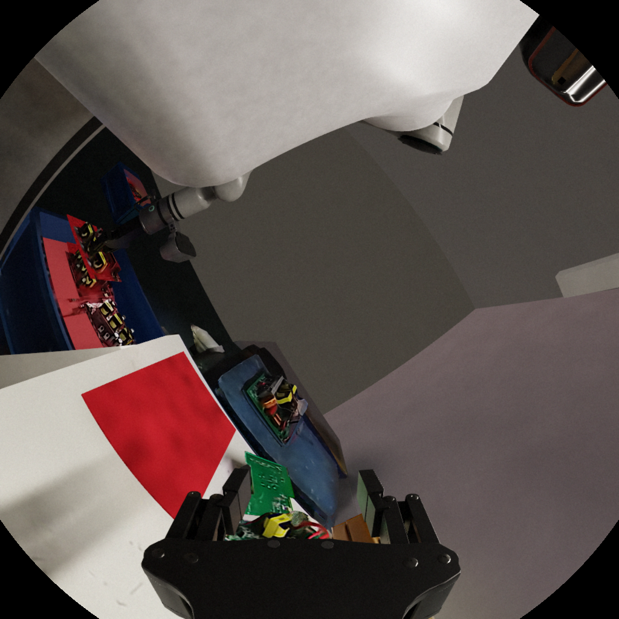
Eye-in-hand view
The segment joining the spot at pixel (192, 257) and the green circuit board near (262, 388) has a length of 345mm.
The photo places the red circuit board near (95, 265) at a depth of 404mm.
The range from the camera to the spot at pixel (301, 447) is 677mm.
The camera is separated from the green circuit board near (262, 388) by 602mm.
